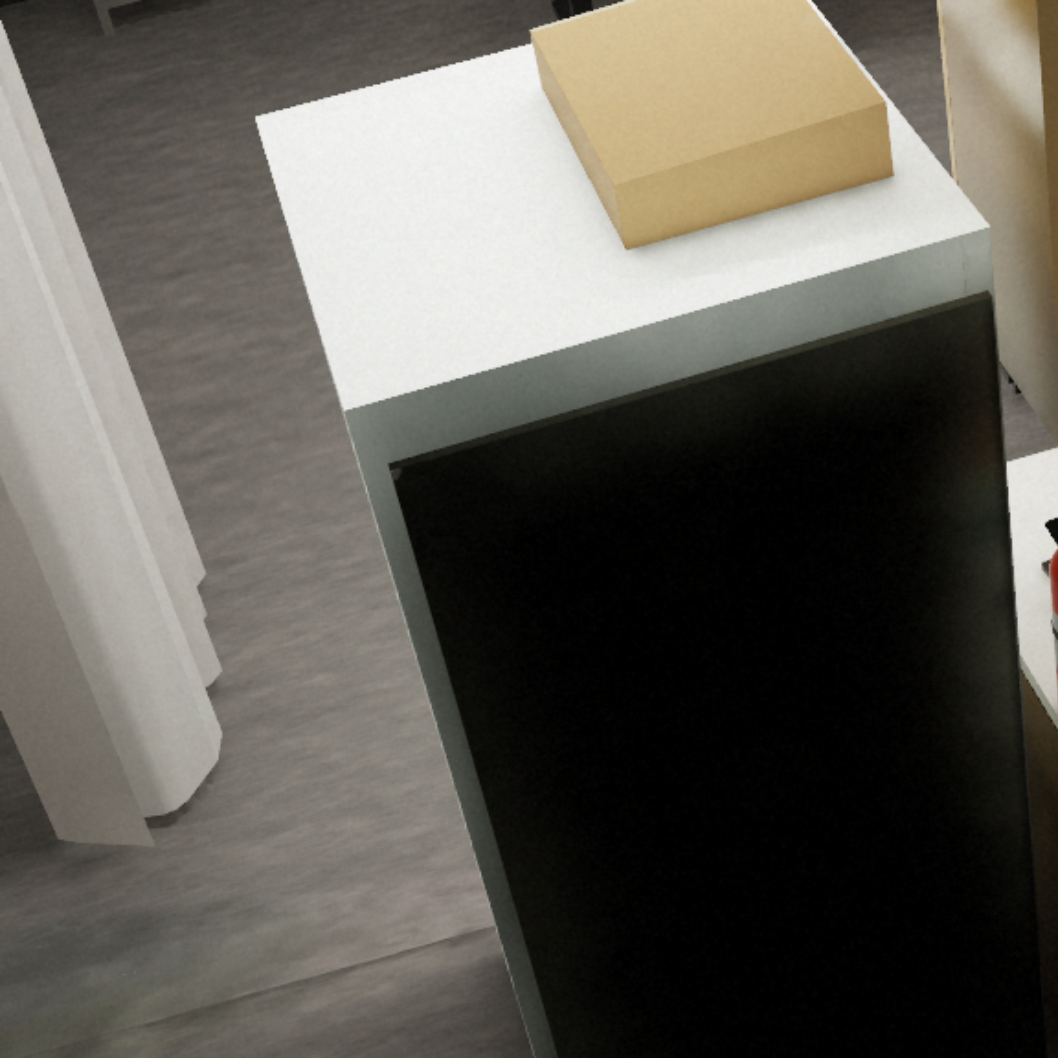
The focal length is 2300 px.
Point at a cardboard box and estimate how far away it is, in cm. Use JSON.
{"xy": [816, 123], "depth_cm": 267.0}
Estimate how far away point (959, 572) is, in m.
2.912
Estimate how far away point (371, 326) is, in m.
2.648
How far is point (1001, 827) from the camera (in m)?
3.222
